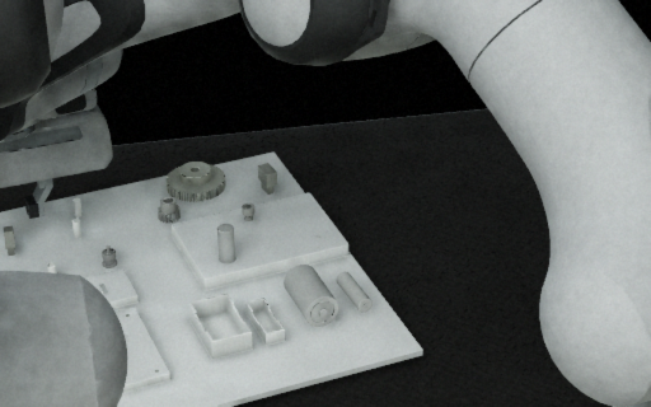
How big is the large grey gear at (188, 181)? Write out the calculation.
Actual size ≈ 6.1 cm
Endpoints: (166, 181), (225, 181)
Apparent size = 225 − 166 = 59 px
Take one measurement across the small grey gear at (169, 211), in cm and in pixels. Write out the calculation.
Actual size ≈ 2.6 cm
Endpoints: (169, 197), (169, 222)
Apparent size = 222 − 197 = 25 px
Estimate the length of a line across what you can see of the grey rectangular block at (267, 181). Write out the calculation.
Actual size ≈ 3.3 cm
Endpoints: (267, 162), (267, 194)
Apparent size = 194 − 162 = 32 px
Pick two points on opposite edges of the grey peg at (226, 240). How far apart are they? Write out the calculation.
Actual size ≈ 3.9 cm
Endpoints: (226, 223), (226, 263)
Apparent size = 263 − 223 = 40 px
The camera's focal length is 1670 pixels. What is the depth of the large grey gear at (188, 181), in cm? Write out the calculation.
Depth = focal length × actual size ÷ apparent size = 1670 × 6.1 ÷ 59 = 172.7 cm
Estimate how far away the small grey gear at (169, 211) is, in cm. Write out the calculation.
Depth = focal length × actual size ÷ apparent size = 1670 × 2.6 ÷ 25 = 173.7 cm
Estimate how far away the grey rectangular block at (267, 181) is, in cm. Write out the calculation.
Depth = focal length × actual size ÷ apparent size = 1670 × 3.3 ÷ 32 = 172.2 cm
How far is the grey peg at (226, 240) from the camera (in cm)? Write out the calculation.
Depth = focal length × actual size ÷ apparent size = 1670 × 3.9 ÷ 40 = 162.8 cm
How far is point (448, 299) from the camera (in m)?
1.596
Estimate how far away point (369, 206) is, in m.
1.736
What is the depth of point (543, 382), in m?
1.489
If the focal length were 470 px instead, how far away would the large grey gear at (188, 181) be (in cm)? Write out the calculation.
Depth = focal length × actual size ÷ apparent size = 470 × 6.1 ÷ 59 = 48.6 cm
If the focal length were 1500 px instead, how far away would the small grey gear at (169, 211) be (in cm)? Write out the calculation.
Depth = focal length × actual size ÷ apparent size = 1500 × 2.6 ÷ 25 = 156.0 cm
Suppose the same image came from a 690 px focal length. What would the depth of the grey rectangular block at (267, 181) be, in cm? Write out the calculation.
Depth = focal length × actual size ÷ apparent size = 690 × 3.3 ÷ 32 = 71.2 cm
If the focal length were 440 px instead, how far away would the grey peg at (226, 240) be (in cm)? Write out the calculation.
Depth = focal length × actual size ÷ apparent size = 440 × 3.9 ÷ 40 = 42.9 cm
